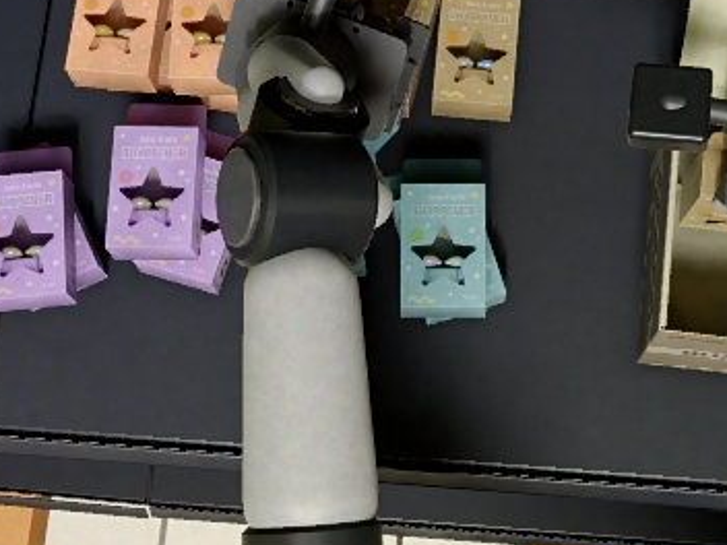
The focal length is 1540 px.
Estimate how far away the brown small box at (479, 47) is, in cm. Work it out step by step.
Actual span ≈ 5.1 cm
Endpoints: (438, 44), (516, 51)
Span in pixels = sqrt((516 - 438)^2 + (51 - 44)^2) = 78 px
Distance from the camera = focal length * actual span / span in pixels = 1540 * 5.1 / 78 = 100.7 cm
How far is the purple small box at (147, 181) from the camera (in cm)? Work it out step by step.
Actual span ≈ 5.5 cm
Endpoints: (109, 179), (201, 185)
Span in pixels = sqrt((201 - 109)^2 + (185 - 179)^2) = 92 px
Distance from the camera = focal length * actual span / span in pixels = 1540 * 5.5 / 92 = 92.1 cm
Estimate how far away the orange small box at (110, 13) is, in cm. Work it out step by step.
Actual span ≈ 5.7 cm
Endpoints: (74, 8), (167, 22)
Span in pixels = sqrt((167 - 74)^2 + (22 - 8)^2) = 94 px
Distance from the camera = focal length * actual span / span in pixels = 1540 * 5.7 / 94 = 93.4 cm
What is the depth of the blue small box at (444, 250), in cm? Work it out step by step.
Actual span ≈ 10.3 cm
Endpoints: (444, 158), (444, 317)
Span in pixels = 317 - 158 = 159 px
Distance from the camera = focal length * actual span / span in pixels = 1540 * 10.3 / 159 = 99.8 cm
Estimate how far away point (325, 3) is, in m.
0.830
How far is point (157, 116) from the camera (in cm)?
96.7
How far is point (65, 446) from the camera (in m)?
0.950
